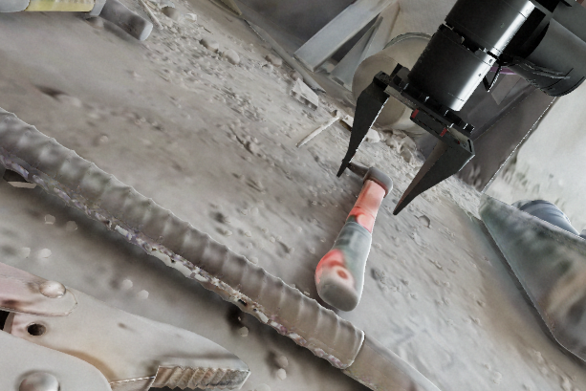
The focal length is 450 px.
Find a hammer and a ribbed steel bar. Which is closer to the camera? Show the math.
Hammer: pixel (349, 260), depth ≈ 25.5 cm
Ribbed steel bar: pixel (10, 140), depth ≈ 17.1 cm
Comparison: 17.1 < 25.5
Answer: ribbed steel bar
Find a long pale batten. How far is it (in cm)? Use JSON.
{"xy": [326, 37], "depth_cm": 105.2}
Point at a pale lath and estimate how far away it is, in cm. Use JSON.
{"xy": [352, 56], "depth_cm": 113.2}
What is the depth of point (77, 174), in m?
0.174
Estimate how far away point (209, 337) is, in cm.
16.8
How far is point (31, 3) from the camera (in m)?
0.323
